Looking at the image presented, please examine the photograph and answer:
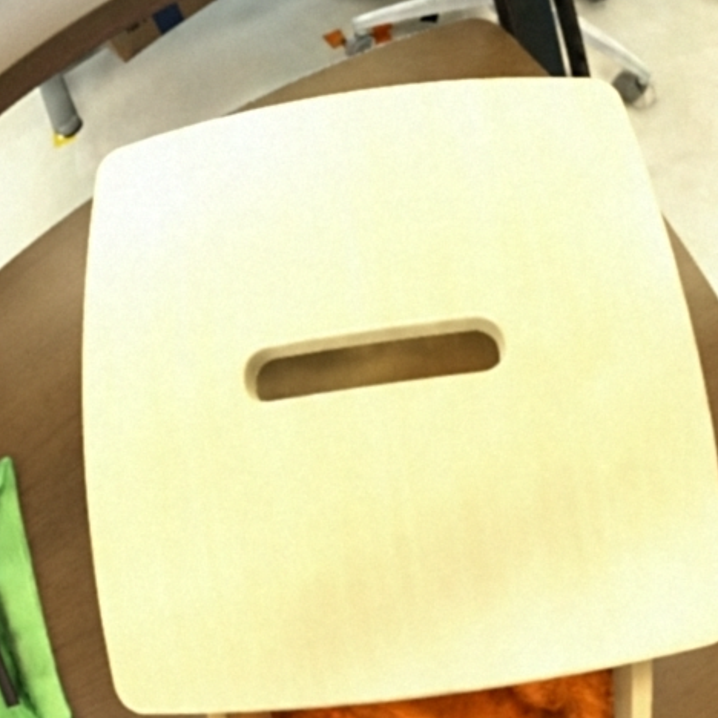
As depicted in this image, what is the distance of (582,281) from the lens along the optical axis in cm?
12.2

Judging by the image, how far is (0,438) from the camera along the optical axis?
25.6cm

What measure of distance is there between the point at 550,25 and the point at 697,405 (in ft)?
0.911

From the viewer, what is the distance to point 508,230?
0.419 ft

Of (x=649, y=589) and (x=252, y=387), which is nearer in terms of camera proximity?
(x=649, y=589)

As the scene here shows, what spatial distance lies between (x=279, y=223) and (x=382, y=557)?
0.267 ft

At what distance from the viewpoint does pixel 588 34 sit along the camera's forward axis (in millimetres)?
1006

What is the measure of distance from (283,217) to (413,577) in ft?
0.291

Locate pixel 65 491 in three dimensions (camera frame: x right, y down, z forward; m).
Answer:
(-0.142, 0.056, 0.242)

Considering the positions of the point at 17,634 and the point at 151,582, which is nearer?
the point at 151,582

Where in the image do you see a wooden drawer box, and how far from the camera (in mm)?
[306,405], 122 mm

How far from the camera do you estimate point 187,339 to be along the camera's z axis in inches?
5.11

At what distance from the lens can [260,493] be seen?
0.118 meters

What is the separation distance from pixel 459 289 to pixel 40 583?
239 mm

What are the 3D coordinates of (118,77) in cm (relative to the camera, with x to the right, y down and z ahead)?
(-62.4, -75.1, 127.7)

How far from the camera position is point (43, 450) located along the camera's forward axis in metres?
0.250

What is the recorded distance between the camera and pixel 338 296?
0.128 metres

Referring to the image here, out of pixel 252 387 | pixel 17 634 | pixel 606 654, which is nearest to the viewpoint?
pixel 606 654
